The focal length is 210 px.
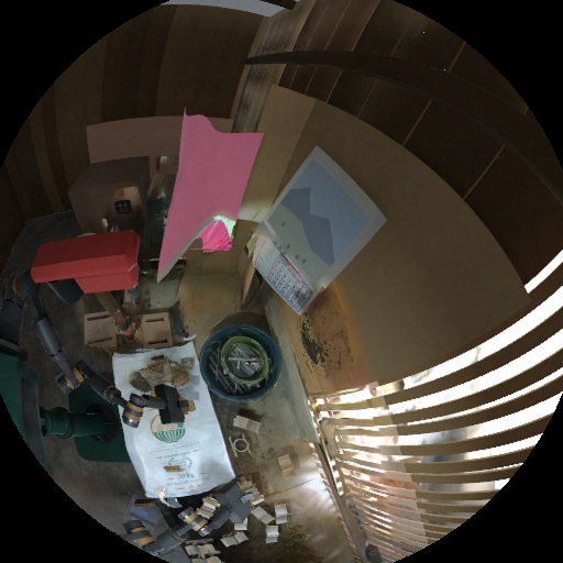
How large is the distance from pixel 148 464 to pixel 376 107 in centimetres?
149.8

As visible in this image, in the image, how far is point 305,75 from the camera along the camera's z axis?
0.61 meters

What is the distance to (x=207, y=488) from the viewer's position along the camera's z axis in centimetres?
52.5

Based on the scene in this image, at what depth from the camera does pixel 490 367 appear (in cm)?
22.2

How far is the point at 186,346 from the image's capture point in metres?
0.87

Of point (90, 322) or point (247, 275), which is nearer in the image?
point (90, 322)

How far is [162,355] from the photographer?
0.81 metres

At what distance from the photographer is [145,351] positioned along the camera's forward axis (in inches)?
30.85

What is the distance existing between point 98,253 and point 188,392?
70.7 centimetres

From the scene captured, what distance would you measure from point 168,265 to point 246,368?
557 mm

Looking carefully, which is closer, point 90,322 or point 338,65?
point 338,65

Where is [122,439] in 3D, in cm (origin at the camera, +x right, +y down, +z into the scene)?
(-91.6, 90.9, 70.0)

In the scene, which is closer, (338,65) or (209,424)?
(338,65)

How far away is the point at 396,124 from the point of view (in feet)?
1.17

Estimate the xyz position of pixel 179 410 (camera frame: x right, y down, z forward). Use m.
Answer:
(-0.363, 0.461, 0.583)

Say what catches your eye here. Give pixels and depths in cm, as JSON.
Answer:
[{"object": "pink sheet", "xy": [208, 207], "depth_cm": 91.5}, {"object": "leaning cardboard sheet", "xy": [244, 262], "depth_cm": 115.4}, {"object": "red machine", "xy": [101, 260], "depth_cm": 34.1}, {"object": "blue plastic tub", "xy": [207, 348], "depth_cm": 86.6}, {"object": "green basket", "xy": [262, 374], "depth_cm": 85.0}]

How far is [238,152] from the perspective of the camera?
27.82 inches

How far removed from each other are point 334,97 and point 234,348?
111.3 centimetres
